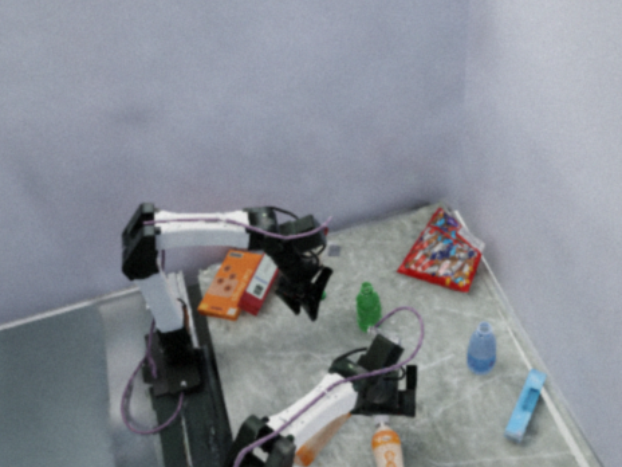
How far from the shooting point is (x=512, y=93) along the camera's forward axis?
143.7 centimetres

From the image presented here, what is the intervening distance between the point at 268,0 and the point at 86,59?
376 millimetres

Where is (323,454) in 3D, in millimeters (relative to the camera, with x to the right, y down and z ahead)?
(28, 473, 1486)

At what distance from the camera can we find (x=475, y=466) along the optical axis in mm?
1424

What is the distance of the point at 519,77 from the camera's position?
4.547 feet

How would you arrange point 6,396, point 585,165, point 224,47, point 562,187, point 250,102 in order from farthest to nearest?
point 6,396 → point 250,102 → point 224,47 → point 562,187 → point 585,165

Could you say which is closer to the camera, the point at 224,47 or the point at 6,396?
the point at 224,47

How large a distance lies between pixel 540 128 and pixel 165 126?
2.614 ft

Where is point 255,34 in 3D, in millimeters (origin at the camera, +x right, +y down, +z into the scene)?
(-113, -410, 1465)

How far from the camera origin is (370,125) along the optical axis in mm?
1714

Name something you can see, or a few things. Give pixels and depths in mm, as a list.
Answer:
- green bottle [366,294]: 1576 mm

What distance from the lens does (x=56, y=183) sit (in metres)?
1.592

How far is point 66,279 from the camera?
1800 millimetres

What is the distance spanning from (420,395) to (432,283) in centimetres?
31.6

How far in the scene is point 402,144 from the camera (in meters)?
1.785

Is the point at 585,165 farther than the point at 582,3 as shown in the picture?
Yes

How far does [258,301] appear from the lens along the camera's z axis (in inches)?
68.19

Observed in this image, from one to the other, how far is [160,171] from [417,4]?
687mm
